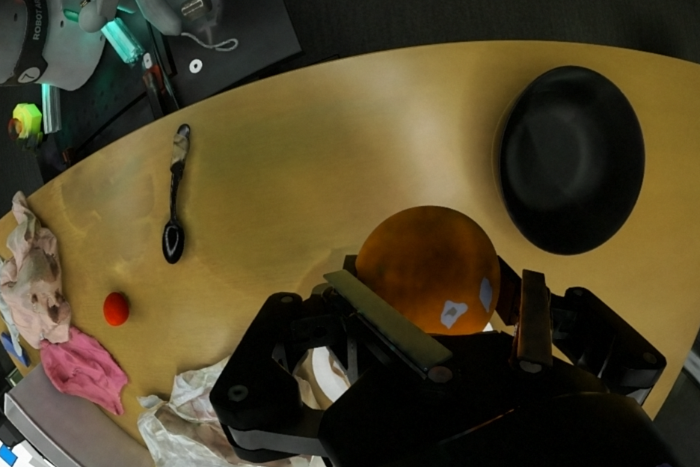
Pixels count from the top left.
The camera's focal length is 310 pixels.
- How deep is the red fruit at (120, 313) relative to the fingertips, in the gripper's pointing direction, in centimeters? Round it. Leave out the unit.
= 11
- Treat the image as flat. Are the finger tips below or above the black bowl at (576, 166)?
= below
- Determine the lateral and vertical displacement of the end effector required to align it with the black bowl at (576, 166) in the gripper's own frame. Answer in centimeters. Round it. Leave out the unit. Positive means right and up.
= 20, 5
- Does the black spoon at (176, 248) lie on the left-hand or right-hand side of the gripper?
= left
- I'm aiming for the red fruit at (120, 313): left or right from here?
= left
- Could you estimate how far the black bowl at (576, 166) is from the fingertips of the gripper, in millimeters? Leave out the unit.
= 243
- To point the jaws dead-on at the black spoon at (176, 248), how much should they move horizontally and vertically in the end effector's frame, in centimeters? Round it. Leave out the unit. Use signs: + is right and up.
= -25, -4
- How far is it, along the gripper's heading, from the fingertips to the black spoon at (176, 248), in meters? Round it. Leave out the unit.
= 0.14
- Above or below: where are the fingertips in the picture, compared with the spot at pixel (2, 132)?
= below
